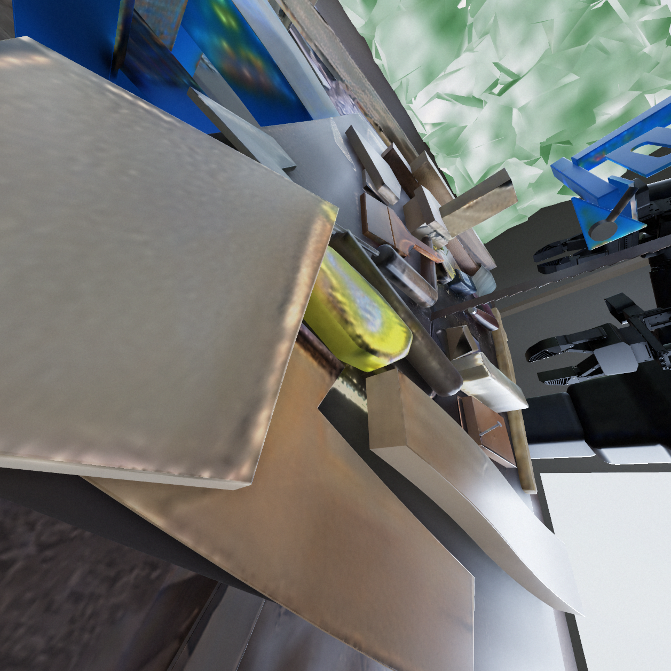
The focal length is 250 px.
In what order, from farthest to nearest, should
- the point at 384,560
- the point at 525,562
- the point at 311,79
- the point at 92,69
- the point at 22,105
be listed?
1. the point at 311,79
2. the point at 92,69
3. the point at 525,562
4. the point at 384,560
5. the point at 22,105

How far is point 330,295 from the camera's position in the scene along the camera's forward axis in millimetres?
179

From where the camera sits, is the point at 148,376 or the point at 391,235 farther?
the point at 391,235

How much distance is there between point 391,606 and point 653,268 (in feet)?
3.950

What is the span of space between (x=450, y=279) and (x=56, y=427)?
0.515 meters

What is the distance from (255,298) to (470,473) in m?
0.206

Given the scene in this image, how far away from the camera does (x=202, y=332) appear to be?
0.093 m

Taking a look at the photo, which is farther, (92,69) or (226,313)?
(92,69)

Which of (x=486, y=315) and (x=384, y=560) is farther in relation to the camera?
(x=486, y=315)

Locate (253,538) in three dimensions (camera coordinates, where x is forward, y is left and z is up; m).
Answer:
(0.107, 0.035, -0.085)

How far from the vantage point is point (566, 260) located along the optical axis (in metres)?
0.627

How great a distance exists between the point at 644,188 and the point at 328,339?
0.748 m

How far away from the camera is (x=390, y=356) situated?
0.639ft

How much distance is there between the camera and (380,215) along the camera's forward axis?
365 mm

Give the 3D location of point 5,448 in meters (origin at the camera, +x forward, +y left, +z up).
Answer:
(0.057, 0.074, -0.025)

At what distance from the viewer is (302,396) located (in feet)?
0.491

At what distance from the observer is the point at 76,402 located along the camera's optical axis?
6.7 centimetres

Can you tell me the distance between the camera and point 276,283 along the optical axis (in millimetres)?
122

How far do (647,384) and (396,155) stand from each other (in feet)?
2.995

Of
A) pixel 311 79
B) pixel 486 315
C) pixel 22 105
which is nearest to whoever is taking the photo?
pixel 22 105

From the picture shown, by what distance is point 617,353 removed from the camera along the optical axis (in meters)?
0.444

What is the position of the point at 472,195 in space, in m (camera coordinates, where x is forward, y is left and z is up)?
(0.437, -0.235, 0.242)

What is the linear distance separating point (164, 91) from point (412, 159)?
49.2cm
